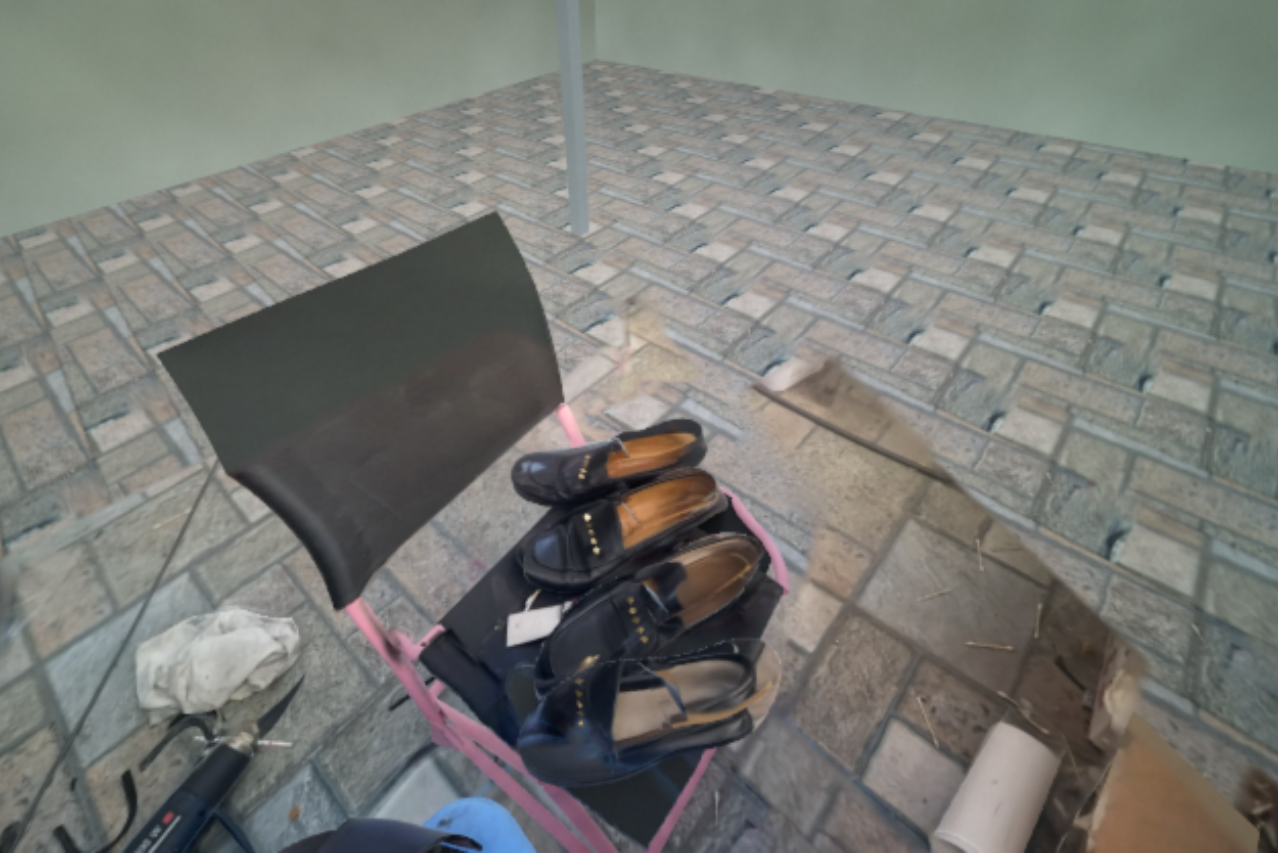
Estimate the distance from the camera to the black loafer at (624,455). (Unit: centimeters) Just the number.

85.1

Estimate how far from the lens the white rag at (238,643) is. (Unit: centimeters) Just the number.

99.5

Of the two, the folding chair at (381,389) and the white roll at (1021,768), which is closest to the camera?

folding chair

